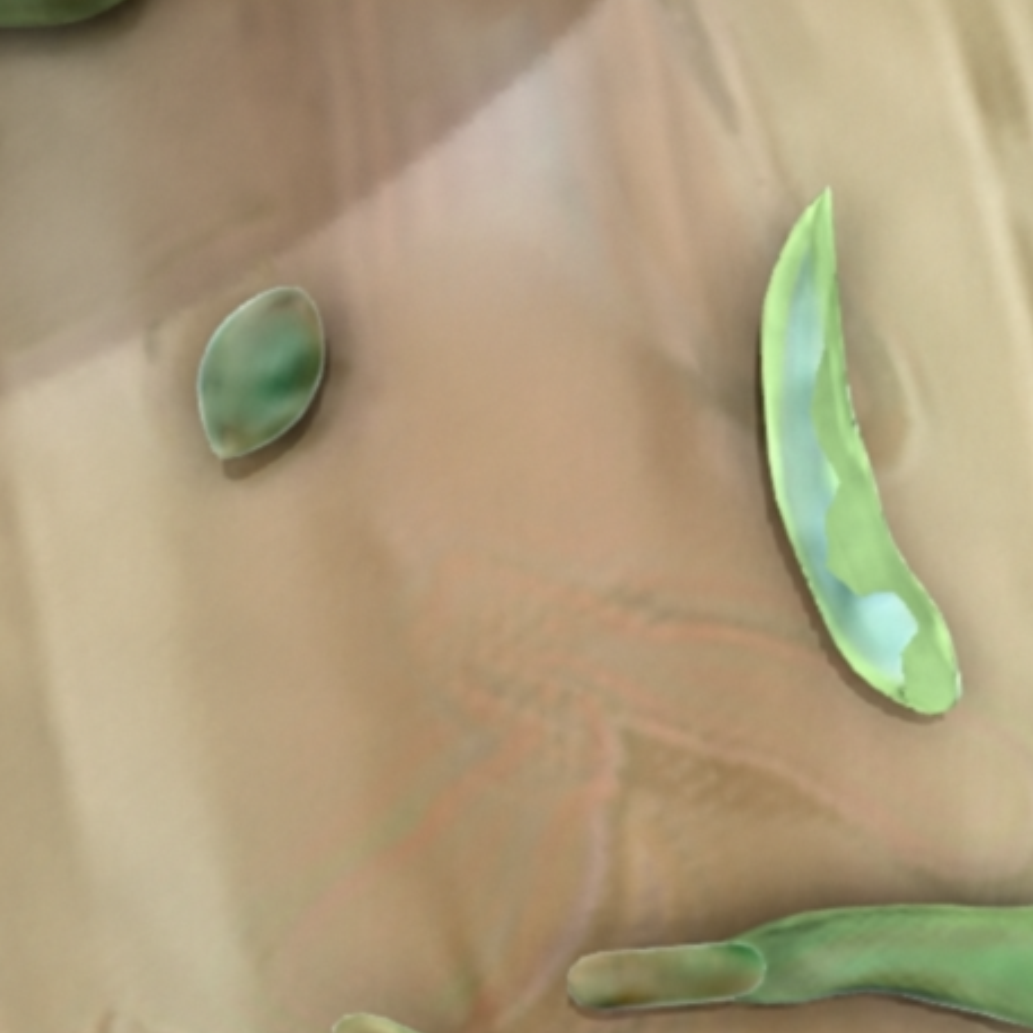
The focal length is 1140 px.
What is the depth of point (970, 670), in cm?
10.4
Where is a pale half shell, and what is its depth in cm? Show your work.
Location: (832, 539)
Edge pixels: (779, 257), (900, 702)
Apparent size = sqrt((900 - 779)**2 + (702 - 257)**2) = 461 px
Real size ~ 4.3 cm
Depth = focal length * real size / apparent size = 1140 * 4.3 / 461 = 10.6 cm
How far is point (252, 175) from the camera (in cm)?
10.5
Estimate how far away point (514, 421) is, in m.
0.105
